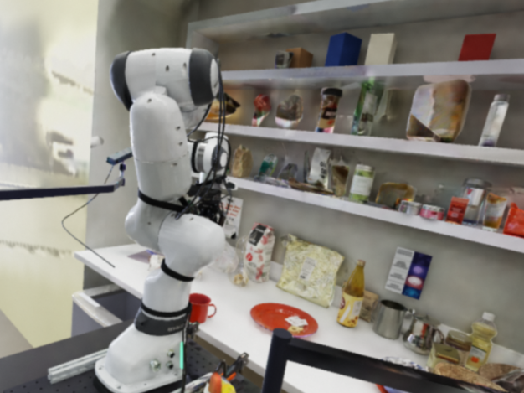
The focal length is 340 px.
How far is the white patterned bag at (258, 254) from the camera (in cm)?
167.7
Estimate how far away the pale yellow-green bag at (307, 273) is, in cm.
156.4
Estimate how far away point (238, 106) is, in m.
1.756
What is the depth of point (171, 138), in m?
0.626
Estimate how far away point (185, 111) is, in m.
0.806
